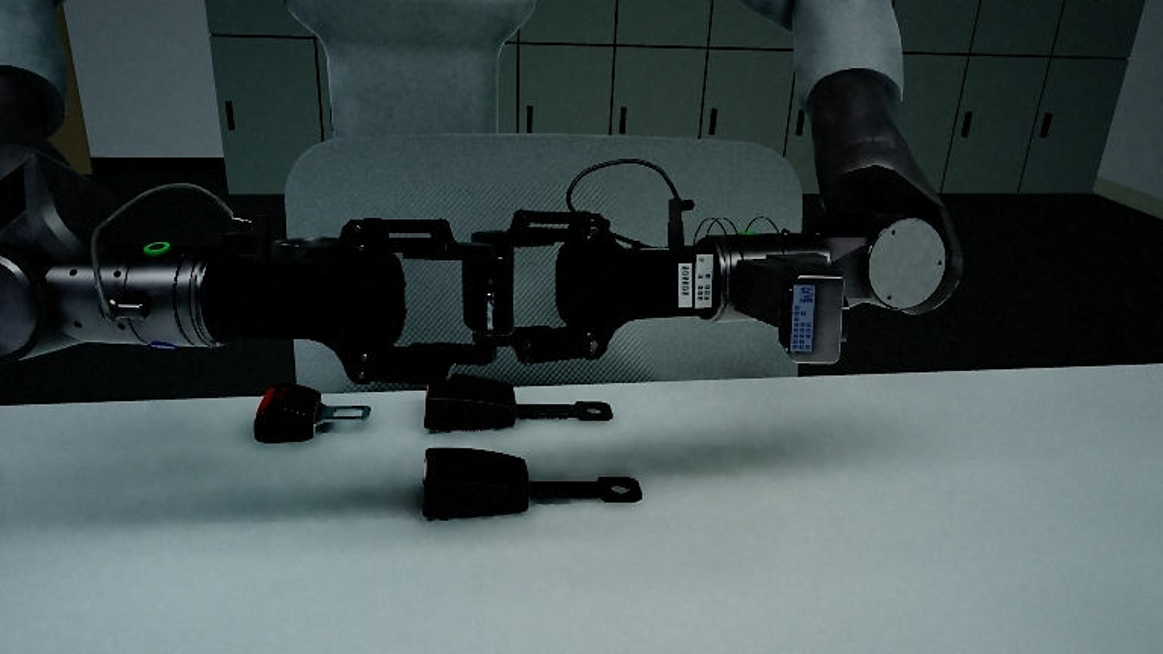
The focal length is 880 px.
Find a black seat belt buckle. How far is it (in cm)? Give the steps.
Location: (503, 489)
Endpoints: (424, 483), (638, 483)
Apparent size = 638 - 424 = 214 px
True size: about 16.0 cm
Distance from the camera = focal length * true size / apparent size = 880 * 16.0 / 214 = 65.8 cm
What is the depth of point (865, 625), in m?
0.529
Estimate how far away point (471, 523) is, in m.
0.607
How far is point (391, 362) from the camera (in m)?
0.484
